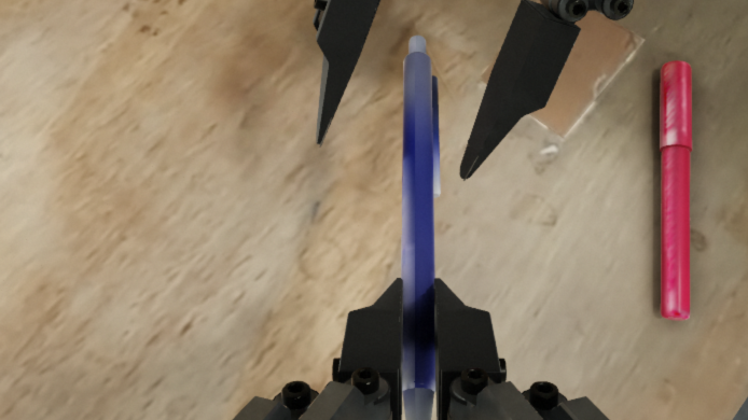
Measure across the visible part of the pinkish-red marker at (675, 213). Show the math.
True span ≈ 8.8 cm
Endpoints: (675, 146), (675, 319)
Span in the image = 319 - 146 = 173 px
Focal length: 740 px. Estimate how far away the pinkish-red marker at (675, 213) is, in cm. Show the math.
Depth = focal length × true span / span in the image = 740 × 8.8 / 173 = 37.6 cm
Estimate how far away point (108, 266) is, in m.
0.373
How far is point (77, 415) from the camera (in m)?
0.349
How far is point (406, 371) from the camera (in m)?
0.187
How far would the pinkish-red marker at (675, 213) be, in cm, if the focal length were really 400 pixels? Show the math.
Depth = focal length × true span / span in the image = 400 × 8.8 / 173 = 20.3 cm
